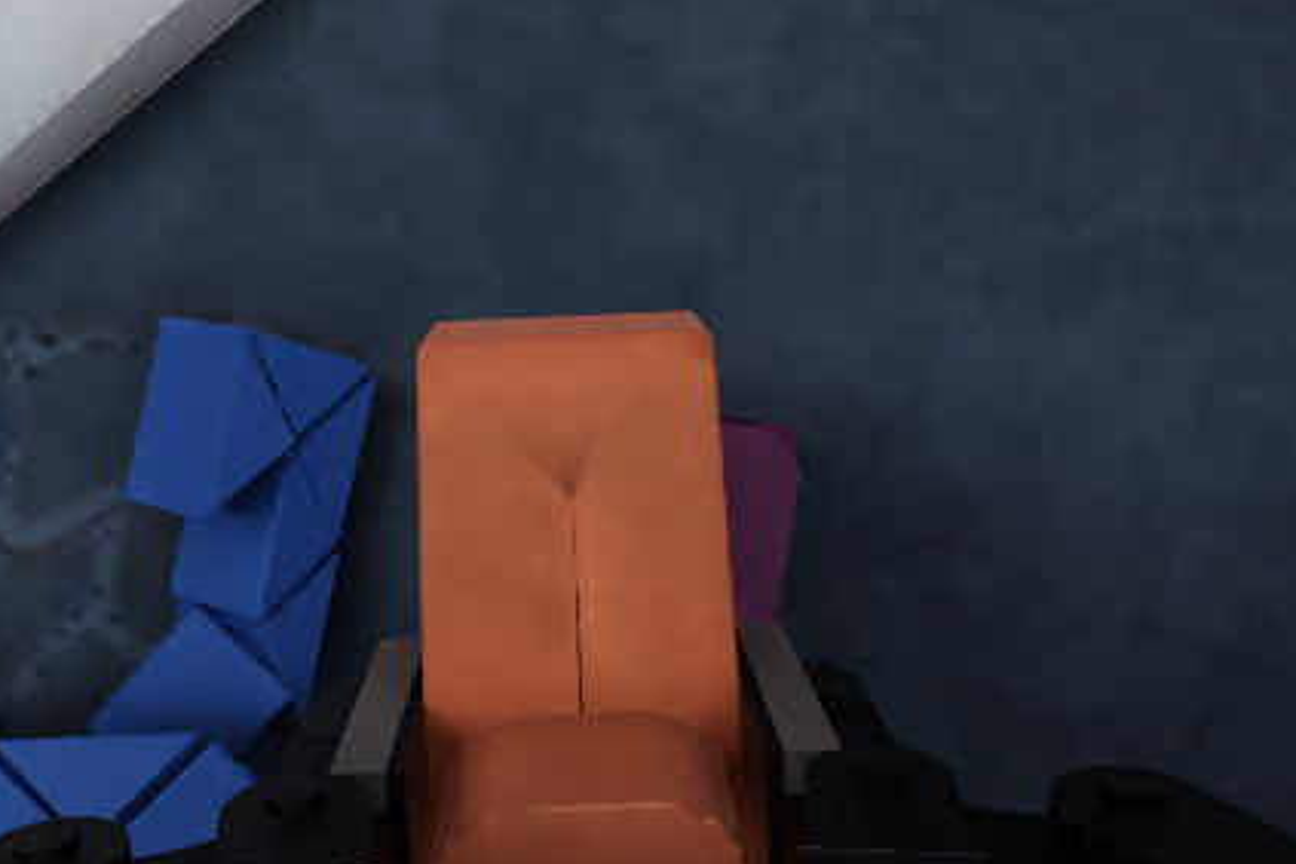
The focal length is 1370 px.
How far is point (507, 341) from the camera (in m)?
0.143
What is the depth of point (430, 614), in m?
0.135
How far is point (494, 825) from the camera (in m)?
0.115
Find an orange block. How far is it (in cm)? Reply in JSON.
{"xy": [540, 828], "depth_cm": 11.5}
